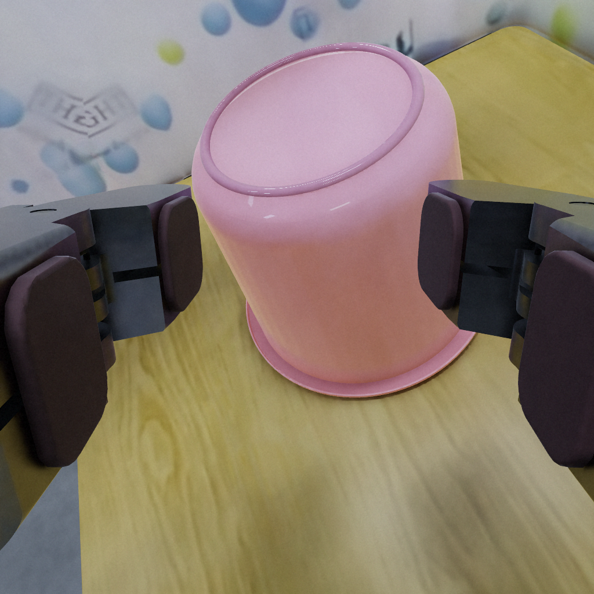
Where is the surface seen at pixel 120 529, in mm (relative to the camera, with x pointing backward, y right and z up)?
(-337, -132, -175)

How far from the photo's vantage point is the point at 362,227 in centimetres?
22.2

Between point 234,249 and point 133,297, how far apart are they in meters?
0.149

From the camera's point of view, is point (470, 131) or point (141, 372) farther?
point (470, 131)

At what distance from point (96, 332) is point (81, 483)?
1.164ft

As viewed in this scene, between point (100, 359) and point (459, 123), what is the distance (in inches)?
18.90

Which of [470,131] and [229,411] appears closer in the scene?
[229,411]

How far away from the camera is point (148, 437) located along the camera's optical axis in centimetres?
37.3

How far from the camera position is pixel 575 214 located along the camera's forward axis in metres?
0.078

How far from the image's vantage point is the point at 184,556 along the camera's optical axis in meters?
0.313

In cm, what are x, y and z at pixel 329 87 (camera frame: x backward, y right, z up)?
(-26.5, 1.9, 12.4)

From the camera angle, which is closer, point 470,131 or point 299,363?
point 299,363

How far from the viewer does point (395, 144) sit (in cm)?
21.7

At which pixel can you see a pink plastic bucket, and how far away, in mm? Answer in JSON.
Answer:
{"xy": [273, 199], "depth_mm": 225}

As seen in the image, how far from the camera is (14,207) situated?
0.096 m

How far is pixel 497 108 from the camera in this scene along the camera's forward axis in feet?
1.521

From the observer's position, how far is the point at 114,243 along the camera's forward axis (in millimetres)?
106

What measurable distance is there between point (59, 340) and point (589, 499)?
1.009 ft
